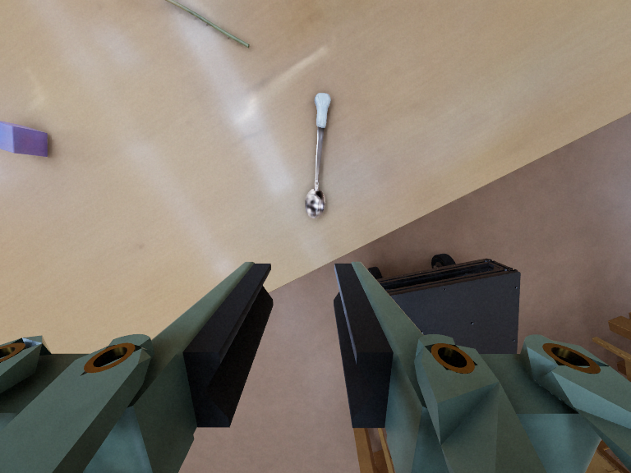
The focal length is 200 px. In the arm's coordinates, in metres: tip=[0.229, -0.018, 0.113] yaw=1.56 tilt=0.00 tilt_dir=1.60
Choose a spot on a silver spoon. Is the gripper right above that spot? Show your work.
Silver spoon: pixel (313, 201)
Where the gripper would land: (310, 220)
Gap right in the picture ≈ 0.004 m
Gap up in the picture ≈ 0.025 m
Picture right, in the arm's axes = (cos(yaw), sin(yaw)) = (cos(1.56), sin(1.56)) = (0.011, 1.000)
Picture up, in the arm's axes = (-sin(yaw), cos(yaw)) = (-1.000, 0.011)
Move = gap right × picture right + gap up × picture up = 0.004 × (0.011, 1.000) + 0.025 × (-1.000, 0.011) = (-0.025, 0.004) m
New position = tip + move = (0.229, -0.018) + (-0.025, 0.004) = (0.204, -0.014) m
Length of the move = √((-0.025)² + 0.004²) = 0.025 m
Lined up (within 0.02 m)? 0.025 ≥ 0.02, so no
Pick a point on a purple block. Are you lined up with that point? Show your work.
Purple block: pixel (33, 145)
Where the gripper would land: (310, 220)
Gap right in the picture ≈ -0.330 m
Gap up in the picture ≈ 0.090 m
Picture right, in the arm's axes = (cos(yaw), sin(yaw)) = (cos(1.56), sin(1.56)) = (0.011, 1.000)
Picture up, in the arm's axes = (-sin(yaw), cos(yaw)) = (-1.000, 0.011)
Move = gap right × picture right + gap up × picture up = -0.330 × (0.011, 1.000) + 0.090 × (-1.000, 0.011) = (-0.094, -0.329) m
New position = tip + move = (0.229, -0.018) + (-0.094, -0.329) = (0.135, -0.347) m
Length of the move = √((-0.094)² + (-0.329)²) = 0.342 m
Lined up (within 0.02 m)? 0.342 ≥ 0.02, so no
